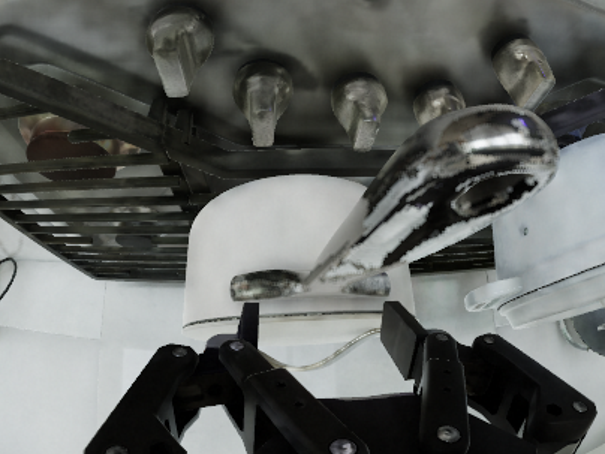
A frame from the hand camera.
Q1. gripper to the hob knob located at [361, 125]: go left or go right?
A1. right

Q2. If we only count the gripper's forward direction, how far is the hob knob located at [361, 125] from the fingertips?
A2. 0.069 m

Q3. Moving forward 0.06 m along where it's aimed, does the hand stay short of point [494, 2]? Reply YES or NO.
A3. NO

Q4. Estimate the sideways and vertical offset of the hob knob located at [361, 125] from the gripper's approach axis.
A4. 0.035 m to the right; 0.094 m up

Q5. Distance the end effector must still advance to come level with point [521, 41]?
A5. 0.038 m

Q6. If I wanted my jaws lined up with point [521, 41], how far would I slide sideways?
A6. 0.144 m to the right

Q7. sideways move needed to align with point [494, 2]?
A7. 0.116 m to the right

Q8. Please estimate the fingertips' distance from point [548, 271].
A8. 0.191 m

